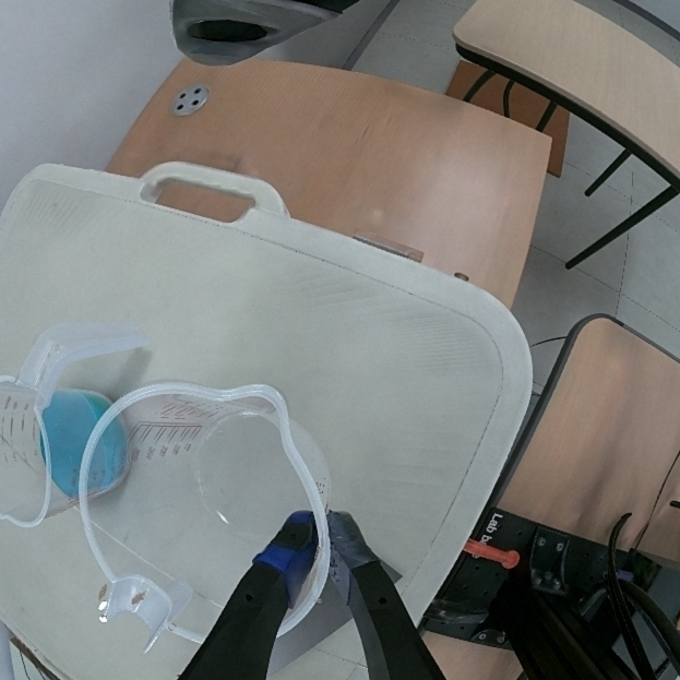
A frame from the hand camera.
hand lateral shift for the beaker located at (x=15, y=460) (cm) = 22 left
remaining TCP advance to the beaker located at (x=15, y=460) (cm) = 4
